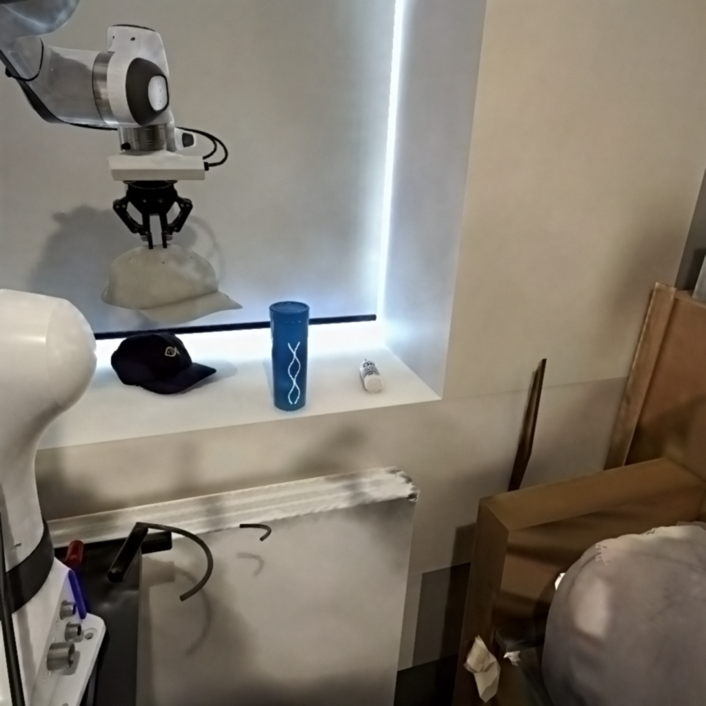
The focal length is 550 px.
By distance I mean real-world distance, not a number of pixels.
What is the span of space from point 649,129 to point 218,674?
4.784ft

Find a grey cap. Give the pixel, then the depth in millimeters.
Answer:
(158,271), 951 millimeters

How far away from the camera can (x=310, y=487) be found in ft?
3.800

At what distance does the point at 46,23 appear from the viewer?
56.6cm

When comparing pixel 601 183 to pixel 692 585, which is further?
pixel 601 183

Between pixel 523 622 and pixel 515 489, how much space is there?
12.90 inches

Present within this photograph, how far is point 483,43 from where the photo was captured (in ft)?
3.157

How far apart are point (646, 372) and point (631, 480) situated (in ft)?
0.898

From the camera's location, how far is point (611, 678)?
2.731ft

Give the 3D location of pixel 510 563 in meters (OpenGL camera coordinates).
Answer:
(0.306, -0.409, -1.062)

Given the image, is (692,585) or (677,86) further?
(677,86)

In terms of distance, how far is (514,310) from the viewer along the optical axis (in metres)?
1.197

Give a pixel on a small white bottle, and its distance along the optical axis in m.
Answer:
[370, 379], 1.227 m

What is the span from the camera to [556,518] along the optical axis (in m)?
1.071

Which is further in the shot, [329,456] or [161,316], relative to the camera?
[329,456]

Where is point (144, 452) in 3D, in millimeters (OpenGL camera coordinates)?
(-396, -189, -1041)

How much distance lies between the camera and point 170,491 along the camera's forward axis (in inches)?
42.89

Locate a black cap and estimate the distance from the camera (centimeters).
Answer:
(130,362), 121.7 centimeters

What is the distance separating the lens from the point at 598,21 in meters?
1.015

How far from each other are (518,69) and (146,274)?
0.765 metres
